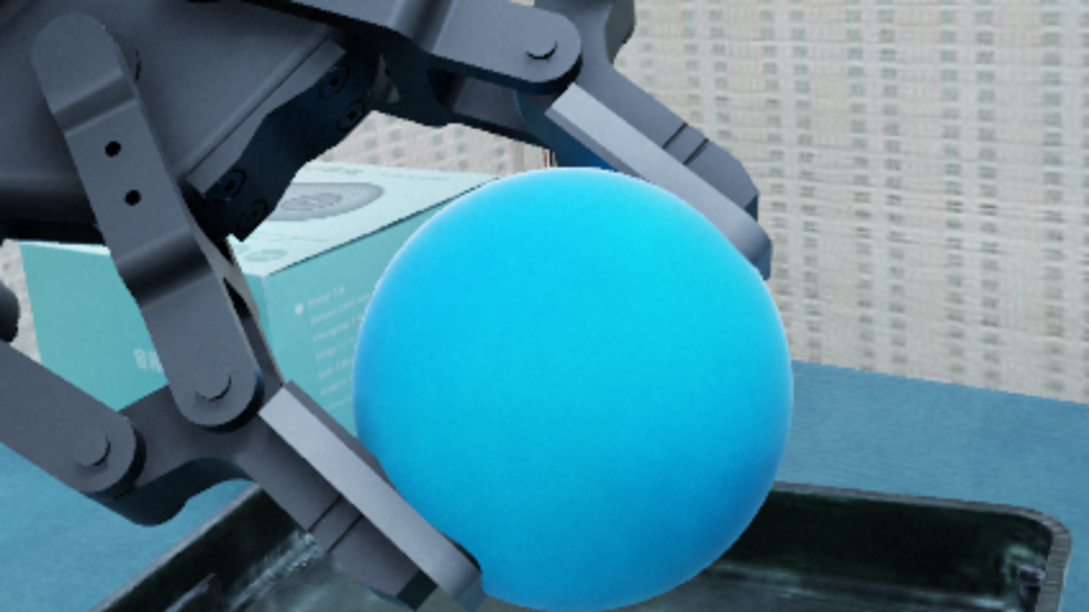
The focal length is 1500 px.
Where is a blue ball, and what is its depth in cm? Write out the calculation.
Pixel: (609, 448)
Edges: (434, 216), (724, 550)
Size in the image = sqrt((724 - 434)**2 + (550 - 216)**2) = 442 px
Real size ~ 5.9 cm
Depth = focal length * real size / size in the image = 1500 * 5.9 / 442 = 20.0 cm
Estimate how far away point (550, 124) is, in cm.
22.3
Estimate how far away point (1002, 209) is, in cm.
91.9
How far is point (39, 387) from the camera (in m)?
0.21
